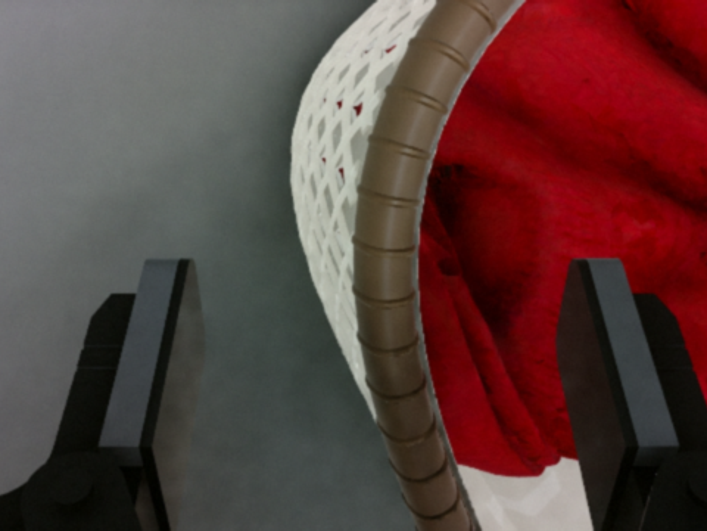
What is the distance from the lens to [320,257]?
228 millimetres

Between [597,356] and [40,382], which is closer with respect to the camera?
[597,356]

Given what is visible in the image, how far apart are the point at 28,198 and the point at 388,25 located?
0.126 meters

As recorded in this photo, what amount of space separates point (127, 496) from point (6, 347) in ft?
0.617

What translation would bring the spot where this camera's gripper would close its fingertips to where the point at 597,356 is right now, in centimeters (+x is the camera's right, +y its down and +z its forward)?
(2.9, 0.6, -1.9)

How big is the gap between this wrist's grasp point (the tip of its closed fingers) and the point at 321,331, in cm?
16.3

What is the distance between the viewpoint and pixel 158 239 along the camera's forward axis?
294mm

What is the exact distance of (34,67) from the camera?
0.895 feet

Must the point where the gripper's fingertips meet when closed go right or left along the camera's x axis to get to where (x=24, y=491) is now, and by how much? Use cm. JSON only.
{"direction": "left", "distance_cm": 4.3}

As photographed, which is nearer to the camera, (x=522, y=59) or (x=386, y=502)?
(x=522, y=59)

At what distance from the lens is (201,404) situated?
12.20 inches

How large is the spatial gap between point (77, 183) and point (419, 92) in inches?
6.56

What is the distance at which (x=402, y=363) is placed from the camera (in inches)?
5.92

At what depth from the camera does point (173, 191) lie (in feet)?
0.958

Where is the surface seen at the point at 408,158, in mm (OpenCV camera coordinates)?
(8, -15, 143)

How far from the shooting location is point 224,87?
11.40 inches

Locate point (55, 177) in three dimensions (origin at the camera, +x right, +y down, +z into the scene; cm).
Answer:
(-8.4, -2.5, 28.1)

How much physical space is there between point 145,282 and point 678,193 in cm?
15.6

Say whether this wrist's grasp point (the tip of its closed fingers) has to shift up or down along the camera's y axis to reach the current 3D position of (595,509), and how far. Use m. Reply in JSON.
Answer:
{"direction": "down", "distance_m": 0.027}

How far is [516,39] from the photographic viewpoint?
24.9cm

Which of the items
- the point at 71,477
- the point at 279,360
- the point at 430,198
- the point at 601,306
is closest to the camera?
the point at 71,477

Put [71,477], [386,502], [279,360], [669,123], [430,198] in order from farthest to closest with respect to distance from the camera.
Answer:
[386,502]
[279,360]
[430,198]
[669,123]
[71,477]

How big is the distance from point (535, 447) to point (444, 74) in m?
0.144

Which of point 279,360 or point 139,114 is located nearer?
point 139,114

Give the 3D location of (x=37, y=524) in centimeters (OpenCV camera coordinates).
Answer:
(-3.6, 2.9, 11.2)

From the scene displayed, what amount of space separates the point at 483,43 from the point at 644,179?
0.112 metres

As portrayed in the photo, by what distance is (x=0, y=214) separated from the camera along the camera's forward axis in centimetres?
27.9
